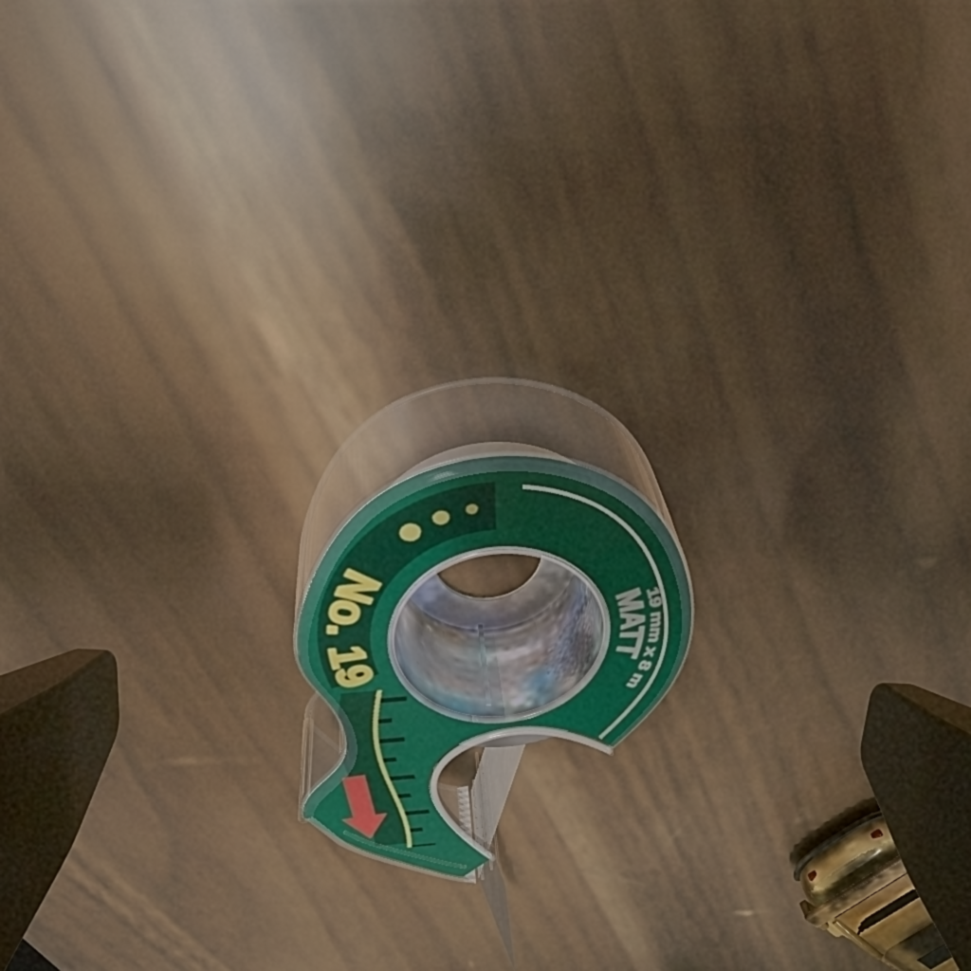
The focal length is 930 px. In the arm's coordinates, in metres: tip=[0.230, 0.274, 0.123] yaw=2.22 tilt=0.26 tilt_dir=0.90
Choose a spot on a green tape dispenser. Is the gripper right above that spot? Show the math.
Green tape dispenser: pixel (382, 699)
Going straight down, the gripper lands at: (472, 516)
Offset right in the picture ≈ -0.013 m
Offset up in the picture ≈ -0.016 m
Picture right, in the arm's axes = (cos(yaw), sin(yaw)) = (cos(2.22), sin(2.22)) = (-0.605, 0.797)
Picture up, in the arm's axes = (-sin(yaw), cos(yaw)) = (-0.797, -0.605)
Move = offset right × picture right + offset up × picture up = -0.013 × (-0.605, 0.797) + (-0.016) × (-0.797, -0.605) = (0.021, -0.001) m
Goal = tip + move = (0.230, 0.274) + (0.021, -0.001) = (0.251, 0.273) m
Distance to move = √(0.021² + (-0.001)²) = 0.021 m
Lined up (within 0.02 m)? 0.021 ≥ 0.02, so no
